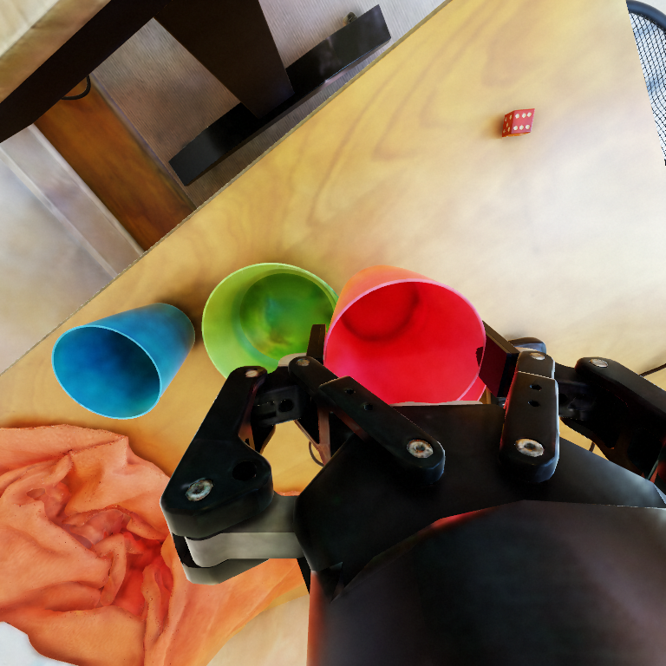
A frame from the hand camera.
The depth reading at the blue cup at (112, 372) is 0.264 meters.
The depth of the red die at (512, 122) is 0.217 meters.
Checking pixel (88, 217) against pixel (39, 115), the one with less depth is pixel (39, 115).
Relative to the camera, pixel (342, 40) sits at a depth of 0.706 meters.
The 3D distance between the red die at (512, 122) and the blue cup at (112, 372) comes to 0.360 meters.
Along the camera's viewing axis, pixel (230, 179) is 0.935 meters out.
